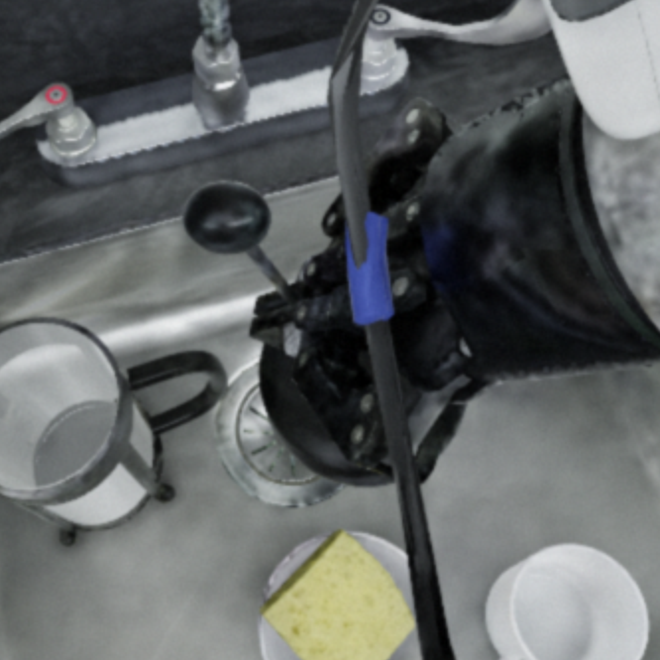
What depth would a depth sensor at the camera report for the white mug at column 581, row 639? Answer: 59.1 centimeters.
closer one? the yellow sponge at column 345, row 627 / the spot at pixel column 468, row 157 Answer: The spot at pixel column 468, row 157.
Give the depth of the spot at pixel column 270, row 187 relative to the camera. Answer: 53.9 centimeters.
